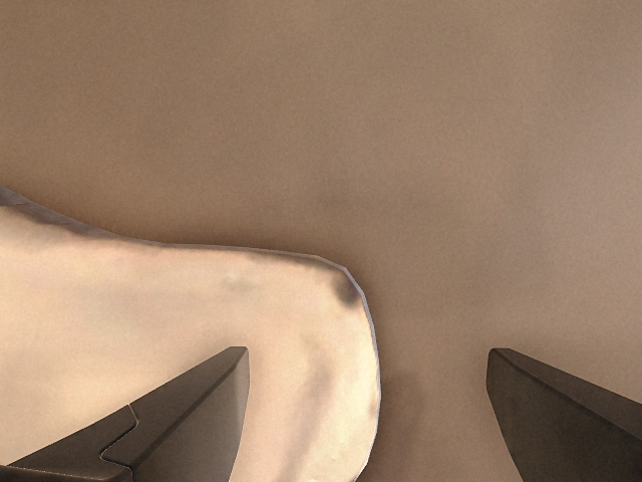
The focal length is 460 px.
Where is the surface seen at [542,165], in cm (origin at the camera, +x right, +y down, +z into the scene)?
(6.3, -2.2, 13.1)

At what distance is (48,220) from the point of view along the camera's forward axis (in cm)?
12.2

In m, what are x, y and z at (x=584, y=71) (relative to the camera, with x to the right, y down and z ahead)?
(0.078, -0.050, 0.136)

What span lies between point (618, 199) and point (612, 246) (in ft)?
0.045

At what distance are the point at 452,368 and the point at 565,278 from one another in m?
0.040

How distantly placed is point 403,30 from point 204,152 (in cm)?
7.0

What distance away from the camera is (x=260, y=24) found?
0.456 ft

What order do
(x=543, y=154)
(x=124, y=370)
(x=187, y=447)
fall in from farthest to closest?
1. (x=543, y=154)
2. (x=124, y=370)
3. (x=187, y=447)

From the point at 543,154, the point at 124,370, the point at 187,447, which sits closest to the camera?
the point at 187,447

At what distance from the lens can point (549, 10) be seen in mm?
139

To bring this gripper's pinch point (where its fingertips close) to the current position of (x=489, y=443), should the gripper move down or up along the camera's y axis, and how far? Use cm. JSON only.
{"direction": "down", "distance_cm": 2.3}

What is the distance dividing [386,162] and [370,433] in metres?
0.073

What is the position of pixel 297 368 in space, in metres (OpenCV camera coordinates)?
(-0.006, 0.030, 0.110)

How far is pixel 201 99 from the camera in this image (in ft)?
0.444

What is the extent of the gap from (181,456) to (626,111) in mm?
145

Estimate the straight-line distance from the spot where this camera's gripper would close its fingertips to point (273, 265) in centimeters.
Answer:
3.4

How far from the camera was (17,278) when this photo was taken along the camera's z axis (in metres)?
0.112

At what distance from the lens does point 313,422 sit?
0.108 m

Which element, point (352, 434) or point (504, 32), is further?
point (504, 32)

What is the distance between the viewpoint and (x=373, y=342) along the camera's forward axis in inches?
4.65

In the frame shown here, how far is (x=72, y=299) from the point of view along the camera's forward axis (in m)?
0.111

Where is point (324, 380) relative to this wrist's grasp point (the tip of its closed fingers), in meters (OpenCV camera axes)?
(-0.010, 0.004, 0.005)

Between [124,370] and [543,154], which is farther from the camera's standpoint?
[543,154]

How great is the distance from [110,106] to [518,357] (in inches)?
5.01

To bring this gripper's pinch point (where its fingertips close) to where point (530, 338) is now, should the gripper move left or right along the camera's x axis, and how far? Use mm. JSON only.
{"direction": "right", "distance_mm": 46}

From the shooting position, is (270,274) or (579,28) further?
(579,28)

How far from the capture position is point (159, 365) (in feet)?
0.358
